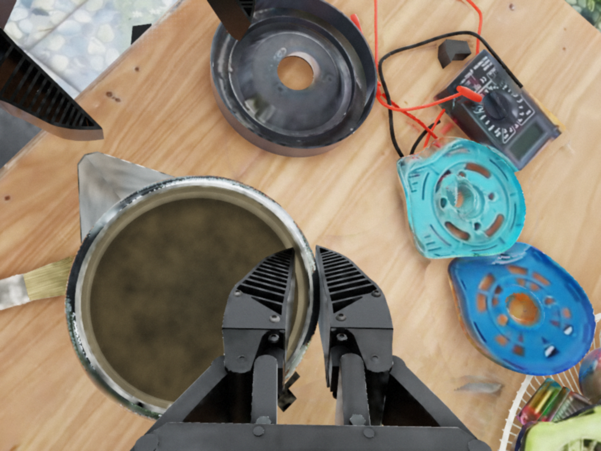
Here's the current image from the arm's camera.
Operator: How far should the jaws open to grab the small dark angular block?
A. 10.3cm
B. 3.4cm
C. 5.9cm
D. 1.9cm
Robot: B. 3.4cm
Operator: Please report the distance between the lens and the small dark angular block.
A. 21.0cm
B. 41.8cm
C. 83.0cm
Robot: B. 41.8cm
